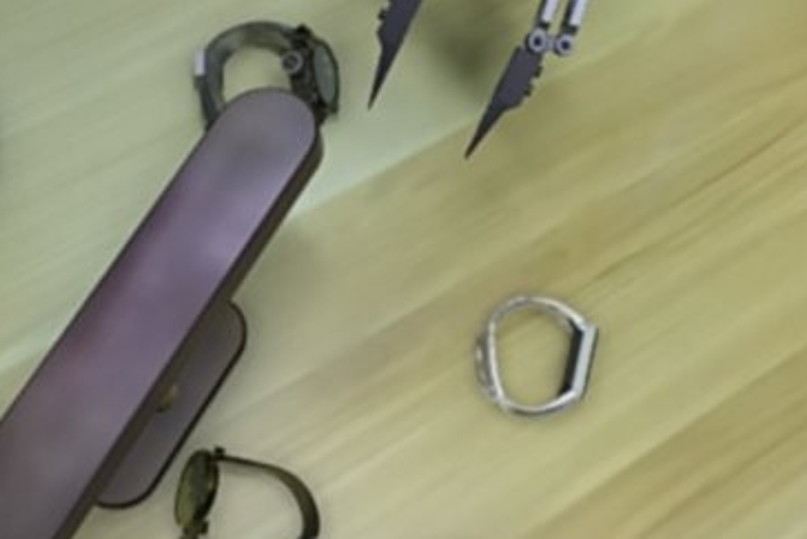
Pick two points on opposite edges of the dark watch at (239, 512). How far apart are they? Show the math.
Physical size: about 7.4 cm
Endpoints: (177, 492), (316, 538)
Size in the image = sqrt((316 - 177)^2 + (538 - 492)^2) = 146 px
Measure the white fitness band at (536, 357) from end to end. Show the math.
Physical size: about 7.0 cm
Endpoints: (536, 297), (536, 416)
Size in the image = 416 - 297 = 119 px
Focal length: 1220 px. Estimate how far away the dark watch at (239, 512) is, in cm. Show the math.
Distance from the camera = focal length * physical size / size in the image = 1220 * 7.4 / 146 = 61.8 cm
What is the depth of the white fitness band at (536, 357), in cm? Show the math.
Distance from the camera = focal length * physical size / size in the image = 1220 * 7.0 / 119 = 71.8 cm
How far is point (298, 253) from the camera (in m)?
0.676
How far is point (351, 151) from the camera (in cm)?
69.9
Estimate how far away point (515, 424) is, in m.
0.679
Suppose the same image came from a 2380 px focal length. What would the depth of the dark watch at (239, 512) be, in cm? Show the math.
Distance from the camera = focal length * physical size / size in the image = 2380 * 7.4 / 146 = 120.6 cm
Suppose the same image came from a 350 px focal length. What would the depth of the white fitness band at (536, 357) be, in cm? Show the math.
Distance from the camera = focal length * physical size / size in the image = 350 * 7.0 / 119 = 20.6 cm
